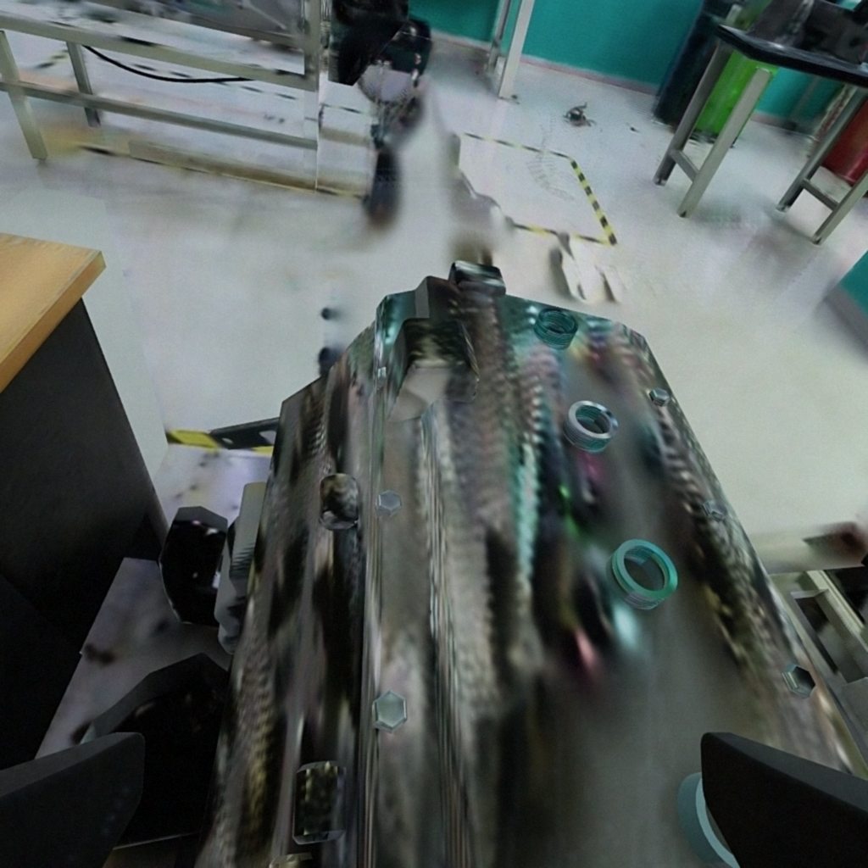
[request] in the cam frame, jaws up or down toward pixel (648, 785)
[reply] down
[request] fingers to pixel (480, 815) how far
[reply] ~0.086 m
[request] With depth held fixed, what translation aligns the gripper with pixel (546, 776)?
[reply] right by 0.036 m and down by 0.045 m
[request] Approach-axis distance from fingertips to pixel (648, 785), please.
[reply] ~0.090 m
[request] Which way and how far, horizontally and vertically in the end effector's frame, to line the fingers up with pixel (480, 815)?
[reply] right by 0.015 m and down by 0.049 m
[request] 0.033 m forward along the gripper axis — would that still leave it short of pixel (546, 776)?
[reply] yes
